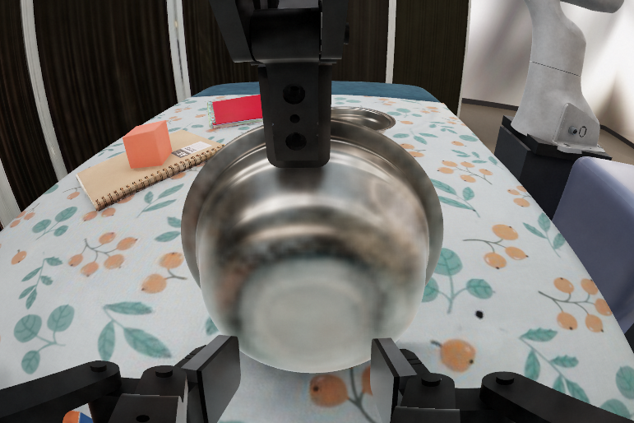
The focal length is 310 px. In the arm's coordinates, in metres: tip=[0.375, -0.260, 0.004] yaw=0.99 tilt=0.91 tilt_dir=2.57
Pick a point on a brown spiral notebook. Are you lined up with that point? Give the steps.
Brown spiral notebook: pixel (116, 173)
Spot straight below the gripper: (309, 415)
Error right in the picture ≈ -0.282 m
Error up in the picture ≈ 0.271 m
Picture right, in the arm's axes = (cos(yaw), sin(yaw)) = (cos(0.99), sin(0.99)) = (0.549, 0.836)
Picture up, in the arm's axes = (-sin(yaw), cos(yaw)) = (-0.836, 0.549)
Move = error right · picture right + error up · picture up = -0.282 · (0.549, 0.836) + 0.271 · (-0.836, 0.549) = (-0.381, -0.087) m
Target = tip + move = (0.375, -0.260) + (-0.381, -0.087) = (-0.006, -0.347) m
Distance to move = √((-0.381)² + (-0.087)²) = 0.391 m
Lined up (within 0.02 m)? 0.391 ≥ 0.02, so no
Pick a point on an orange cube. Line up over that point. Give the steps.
Orange cube: pixel (147, 138)
Spot straight below the gripper: (309, 415)
Error right in the picture ≈ -0.223 m
Error up in the picture ≈ 0.285 m
Picture right, in the arm's axes = (cos(yaw), sin(yaw)) = (cos(0.99), sin(0.99)) = (0.549, 0.836)
Picture up, in the arm's axes = (-sin(yaw), cos(yaw)) = (-0.836, 0.549)
Move = error right · picture right + error up · picture up = -0.223 · (0.549, 0.836) + 0.285 · (-0.836, 0.549) = (-0.361, -0.030) m
Target = tip + move = (0.375, -0.260) + (-0.361, -0.030) = (0.014, -0.290) m
Distance to move = √((-0.361)² + (-0.030)²) = 0.362 m
Lined up before the move (within 0.02 m)? 0.362 ≥ 0.02, so no
